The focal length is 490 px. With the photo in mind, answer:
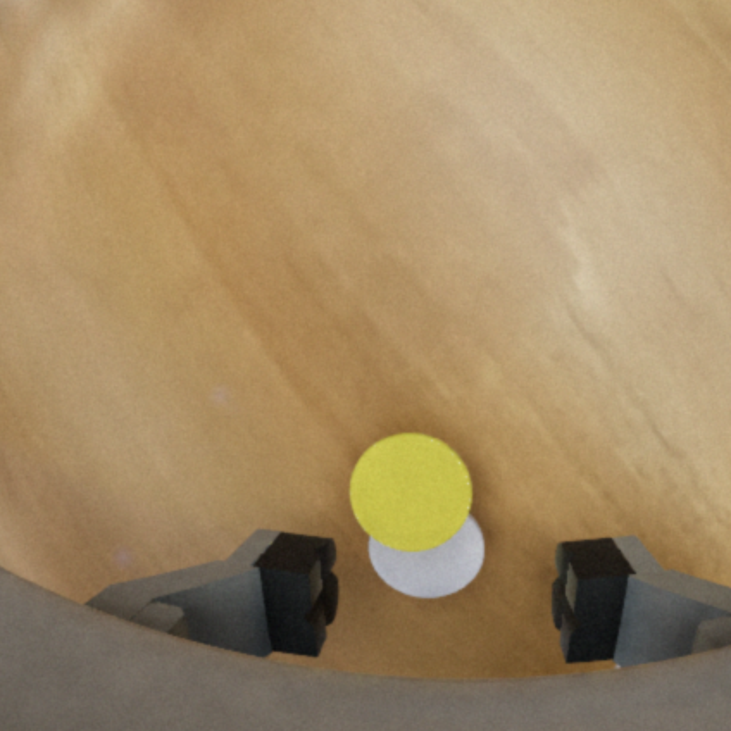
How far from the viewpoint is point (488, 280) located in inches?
4.44

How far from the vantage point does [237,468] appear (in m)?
0.130

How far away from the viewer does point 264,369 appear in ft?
0.412

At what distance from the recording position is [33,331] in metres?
0.140

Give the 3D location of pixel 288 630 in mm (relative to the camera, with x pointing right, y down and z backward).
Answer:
(-14, 45, -75)

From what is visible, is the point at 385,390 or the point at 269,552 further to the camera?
the point at 385,390

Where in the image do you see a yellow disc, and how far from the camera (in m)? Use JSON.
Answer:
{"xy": [404, 473], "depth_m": 0.116}

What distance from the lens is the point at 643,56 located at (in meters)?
0.098

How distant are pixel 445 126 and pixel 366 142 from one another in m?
0.020

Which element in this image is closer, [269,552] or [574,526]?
[269,552]

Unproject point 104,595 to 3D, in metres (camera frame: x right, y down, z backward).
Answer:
(-0.037, 0.033, -0.058)

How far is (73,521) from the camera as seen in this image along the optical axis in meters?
0.145

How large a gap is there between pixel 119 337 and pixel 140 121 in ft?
0.210

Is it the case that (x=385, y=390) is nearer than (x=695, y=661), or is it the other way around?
(x=695, y=661)

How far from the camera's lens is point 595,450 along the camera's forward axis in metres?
0.113

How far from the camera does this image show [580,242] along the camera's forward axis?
10.8 centimetres

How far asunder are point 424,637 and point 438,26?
0.555ft

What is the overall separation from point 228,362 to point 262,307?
0.018m
